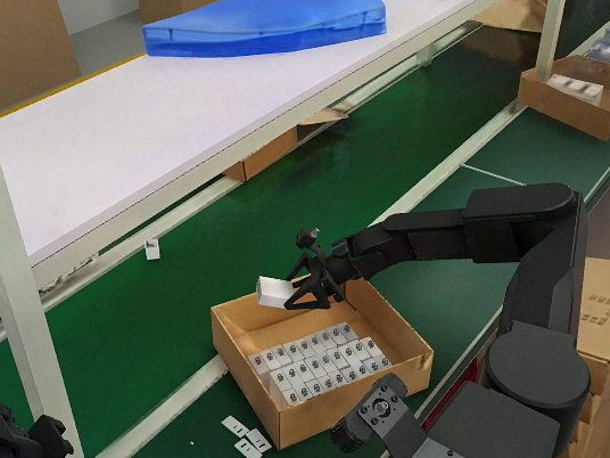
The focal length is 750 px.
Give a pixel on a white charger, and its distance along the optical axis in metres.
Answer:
[275, 295], 1.327 metres

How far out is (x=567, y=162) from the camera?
2090 mm

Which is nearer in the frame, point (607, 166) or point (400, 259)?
point (400, 259)

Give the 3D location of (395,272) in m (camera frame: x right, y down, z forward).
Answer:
(0.204, 0.099, 1.700)

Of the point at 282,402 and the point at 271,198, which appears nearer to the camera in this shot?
the point at 282,402

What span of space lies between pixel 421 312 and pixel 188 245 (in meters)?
0.584

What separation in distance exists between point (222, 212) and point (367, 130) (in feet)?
1.933

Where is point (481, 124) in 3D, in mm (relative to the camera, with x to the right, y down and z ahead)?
(536, -316, 2286)

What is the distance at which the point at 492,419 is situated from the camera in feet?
2.640

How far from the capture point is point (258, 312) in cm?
151.9

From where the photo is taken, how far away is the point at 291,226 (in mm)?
1861

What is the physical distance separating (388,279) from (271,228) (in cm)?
34.1

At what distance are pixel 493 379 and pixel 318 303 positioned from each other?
0.511 m

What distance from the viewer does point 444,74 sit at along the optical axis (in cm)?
259.2

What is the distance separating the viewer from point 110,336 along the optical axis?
154.4cm

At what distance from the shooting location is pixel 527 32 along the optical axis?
2.901 metres

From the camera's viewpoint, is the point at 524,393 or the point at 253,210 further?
the point at 253,210

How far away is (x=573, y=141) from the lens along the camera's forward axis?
2.184 metres
